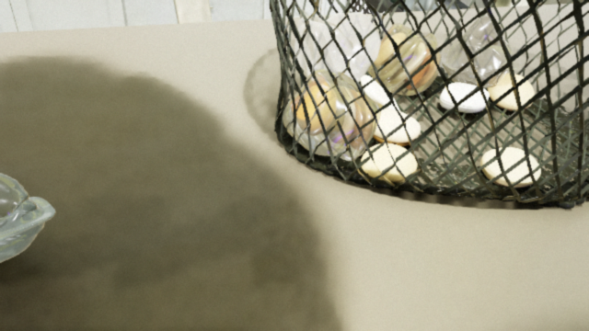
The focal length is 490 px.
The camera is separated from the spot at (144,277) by 16.3 centimeters.
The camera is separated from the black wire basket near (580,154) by 17.8 centimeters.
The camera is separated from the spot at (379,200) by 20.3 centimeters.
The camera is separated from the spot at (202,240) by 17.8 centimeters.
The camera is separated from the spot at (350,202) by 20.1 centimeters.
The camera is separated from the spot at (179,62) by 29.4 centimeters.
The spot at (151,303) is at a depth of 15.5 centimeters.
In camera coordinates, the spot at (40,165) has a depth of 20.7 centimeters.
